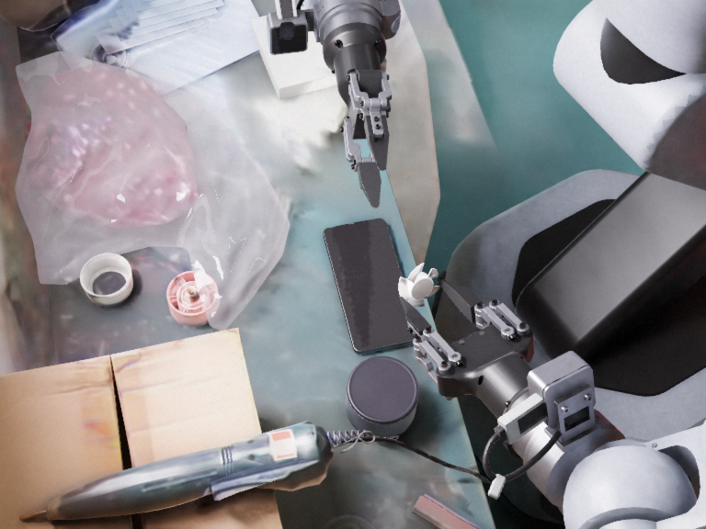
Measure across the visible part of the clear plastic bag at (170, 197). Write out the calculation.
Physical span ≈ 31.0 cm
Opposite edges: (22, 159), (288, 229)
Span in the image = √((288 - 22)² + (229 - 159)²) = 275 px
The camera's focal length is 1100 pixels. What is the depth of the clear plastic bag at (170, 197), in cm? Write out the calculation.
Distance = focal length × physical span / span in the image = 1100 × 31.0 / 275 = 124.0 cm
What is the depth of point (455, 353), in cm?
92.0
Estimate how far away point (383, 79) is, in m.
1.109
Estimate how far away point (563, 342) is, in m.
1.530
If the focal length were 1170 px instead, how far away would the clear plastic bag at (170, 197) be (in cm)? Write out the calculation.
Distance = focal length × physical span / span in the image = 1170 × 31.0 / 275 = 131.9 cm
